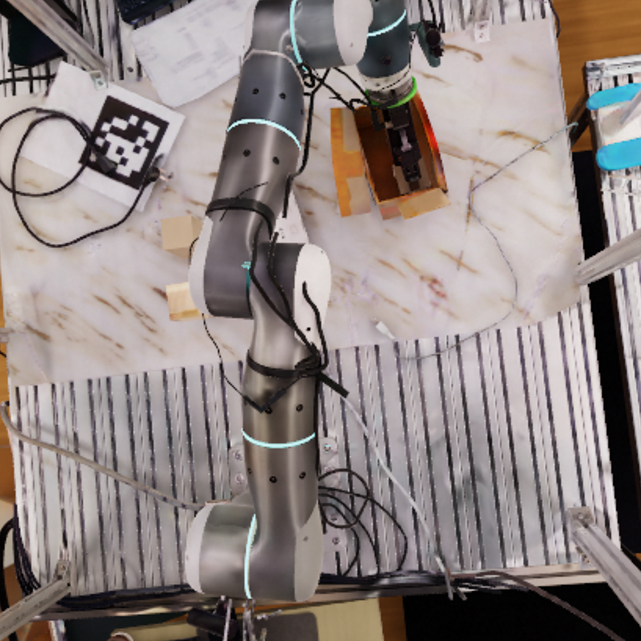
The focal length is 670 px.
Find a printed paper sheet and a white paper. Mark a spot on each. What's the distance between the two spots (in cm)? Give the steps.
Printed paper sheet: at (195, 35), depth ≈ 140.8 cm
White paper: at (152, 137), depth ≈ 140.5 cm
Gap in the image plane ≈ 23.2 cm
Depth gap = 140.8 − 140.5 = 0.3 cm
Total distance = √(gap in the image plane² + depth gap²) = √(23.2² + 0.3²) = 23.2 cm
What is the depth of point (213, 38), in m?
1.403
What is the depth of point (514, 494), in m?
1.297
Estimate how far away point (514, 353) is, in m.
1.312
